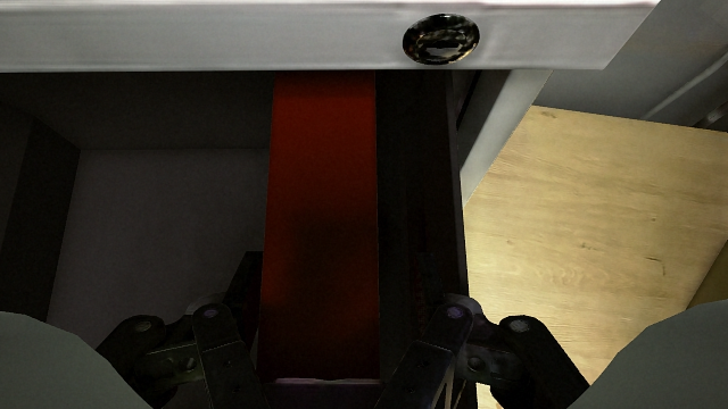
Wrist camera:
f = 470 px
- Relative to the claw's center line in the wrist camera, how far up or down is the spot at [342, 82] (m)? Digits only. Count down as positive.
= -0.073
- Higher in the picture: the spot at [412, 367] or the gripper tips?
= the gripper tips
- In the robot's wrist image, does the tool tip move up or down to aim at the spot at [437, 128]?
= up
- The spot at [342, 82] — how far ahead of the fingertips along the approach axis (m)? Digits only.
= 0.016
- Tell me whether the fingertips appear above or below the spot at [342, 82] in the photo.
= below
